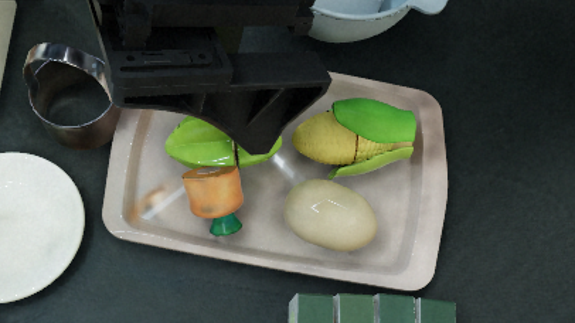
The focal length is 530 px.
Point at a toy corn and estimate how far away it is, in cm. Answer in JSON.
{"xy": [391, 122], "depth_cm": 34.0}
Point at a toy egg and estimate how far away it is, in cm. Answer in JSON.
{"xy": [332, 203], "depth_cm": 31.7}
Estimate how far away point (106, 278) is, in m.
0.339
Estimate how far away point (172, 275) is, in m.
0.342
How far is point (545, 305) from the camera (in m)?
0.350
